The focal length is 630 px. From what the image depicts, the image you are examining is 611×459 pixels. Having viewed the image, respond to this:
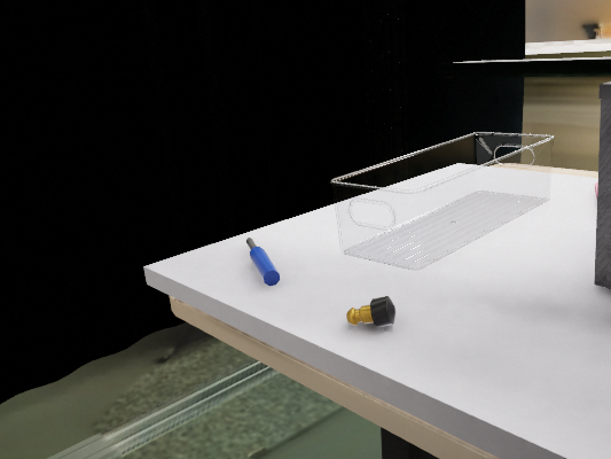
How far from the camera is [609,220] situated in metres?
0.45

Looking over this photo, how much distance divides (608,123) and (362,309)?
0.21m

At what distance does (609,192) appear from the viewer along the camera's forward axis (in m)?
0.45

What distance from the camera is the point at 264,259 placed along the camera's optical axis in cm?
56.5

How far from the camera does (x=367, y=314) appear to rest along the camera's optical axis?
44.4cm

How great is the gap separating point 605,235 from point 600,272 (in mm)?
30

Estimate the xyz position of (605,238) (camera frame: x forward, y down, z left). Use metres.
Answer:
(0.456, 0.006, -0.219)

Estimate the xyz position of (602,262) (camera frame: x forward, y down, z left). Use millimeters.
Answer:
(463, 24, -220)

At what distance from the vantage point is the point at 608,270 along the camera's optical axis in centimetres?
46.1

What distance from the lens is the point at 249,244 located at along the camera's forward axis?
0.63m

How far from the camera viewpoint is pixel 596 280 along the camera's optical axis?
0.47 metres

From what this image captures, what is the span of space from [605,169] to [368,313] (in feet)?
0.65

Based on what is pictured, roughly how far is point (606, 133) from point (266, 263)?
0.29 meters

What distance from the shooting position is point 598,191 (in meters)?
0.45
